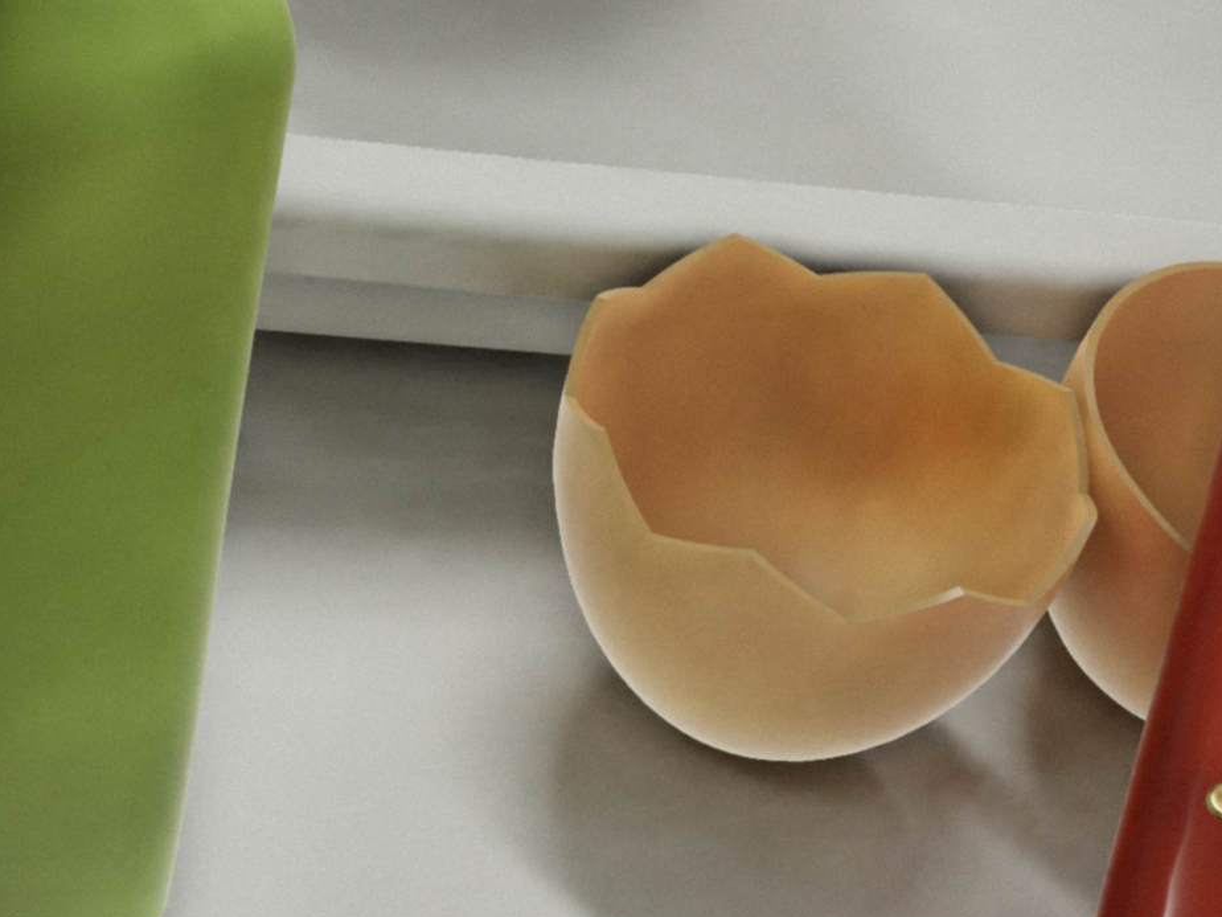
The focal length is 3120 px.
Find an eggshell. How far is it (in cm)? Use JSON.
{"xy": [725, 457], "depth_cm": 27.6}
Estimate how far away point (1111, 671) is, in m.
0.269
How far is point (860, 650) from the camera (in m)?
0.240
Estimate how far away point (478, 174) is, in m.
0.273
